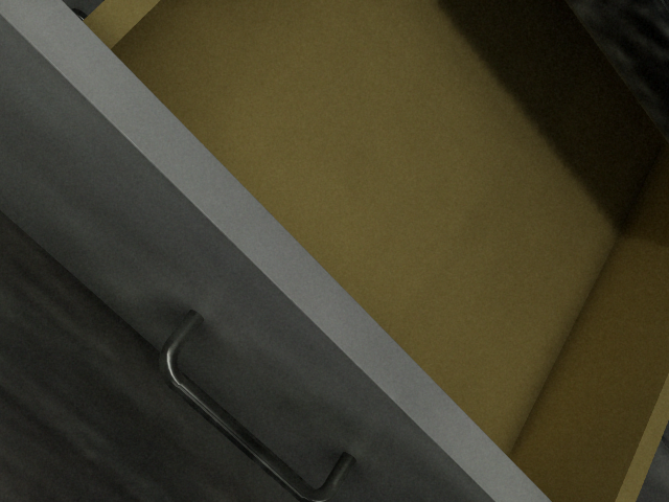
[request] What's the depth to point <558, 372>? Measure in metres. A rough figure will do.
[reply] 0.52 meters
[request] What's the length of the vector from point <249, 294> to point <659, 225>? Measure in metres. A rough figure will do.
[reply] 0.33 meters
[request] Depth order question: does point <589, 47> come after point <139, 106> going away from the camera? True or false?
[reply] true
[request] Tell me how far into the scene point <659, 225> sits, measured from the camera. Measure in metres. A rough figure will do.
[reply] 0.56 meters
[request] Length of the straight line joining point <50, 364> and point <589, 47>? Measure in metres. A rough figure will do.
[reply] 0.76 meters
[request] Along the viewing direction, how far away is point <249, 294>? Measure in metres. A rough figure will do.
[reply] 0.33 meters
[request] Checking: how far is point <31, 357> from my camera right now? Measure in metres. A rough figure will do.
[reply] 1.06 meters
